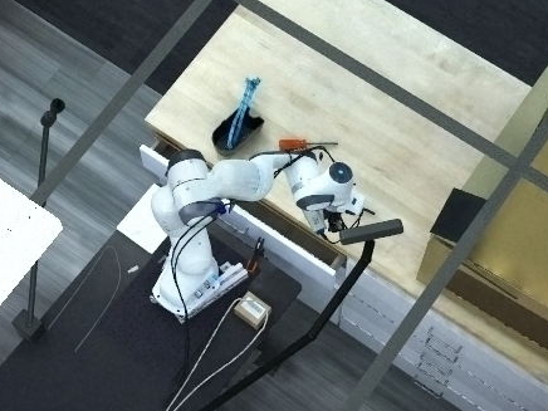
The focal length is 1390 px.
In this image, is the small carton at (x=258, y=314) over 9.8 m away from the camera? Write 1 for yes and 0 for no.
0

Guess how far the black bin at (x=220, y=135) is from the lens. Report lengths in metres.
4.48

How far from the camera would you say the drawer at (x=466, y=404) is? Report lengths in metres.
4.80

